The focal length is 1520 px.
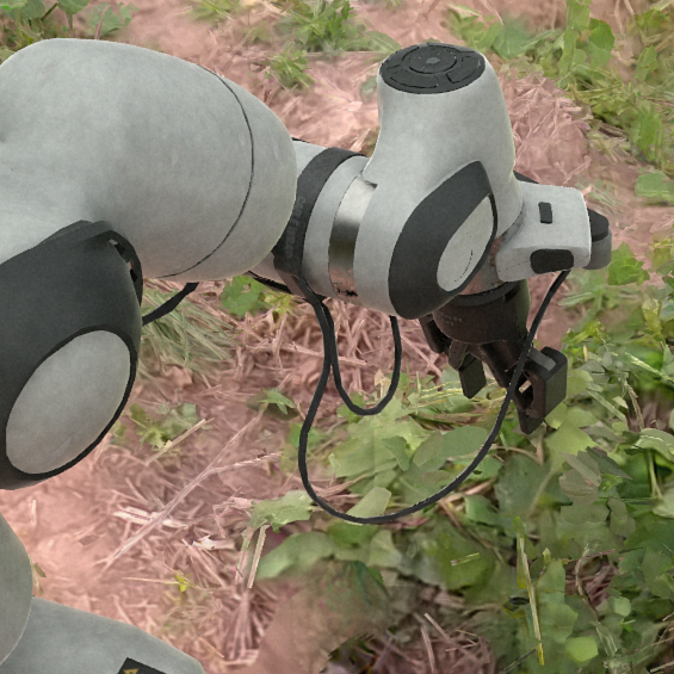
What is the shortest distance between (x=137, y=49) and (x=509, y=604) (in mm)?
965

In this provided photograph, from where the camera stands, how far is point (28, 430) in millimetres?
600

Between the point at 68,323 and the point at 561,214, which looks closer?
the point at 68,323

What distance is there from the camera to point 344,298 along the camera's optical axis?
3.231ft

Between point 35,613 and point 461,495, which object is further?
point 461,495

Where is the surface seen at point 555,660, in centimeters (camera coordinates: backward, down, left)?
(-148.6, 31.7, -21.4)

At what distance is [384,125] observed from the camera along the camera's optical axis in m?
0.965

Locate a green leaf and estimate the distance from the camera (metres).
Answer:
[586,492], 1.482 metres

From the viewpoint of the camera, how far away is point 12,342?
585mm

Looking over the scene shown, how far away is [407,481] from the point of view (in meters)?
1.655

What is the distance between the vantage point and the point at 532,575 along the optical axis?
154.1 centimetres

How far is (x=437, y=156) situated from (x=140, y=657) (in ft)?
1.167

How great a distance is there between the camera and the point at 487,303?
109.3 cm

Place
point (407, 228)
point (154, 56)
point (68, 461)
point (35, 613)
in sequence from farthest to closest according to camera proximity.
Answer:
point (407, 228) > point (35, 613) > point (154, 56) > point (68, 461)

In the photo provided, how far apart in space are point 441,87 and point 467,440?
0.707 metres

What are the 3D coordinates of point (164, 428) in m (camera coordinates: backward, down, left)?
(-1.763, 0.107, 0.201)

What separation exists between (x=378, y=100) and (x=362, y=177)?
0.193 ft

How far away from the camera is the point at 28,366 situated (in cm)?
58.8
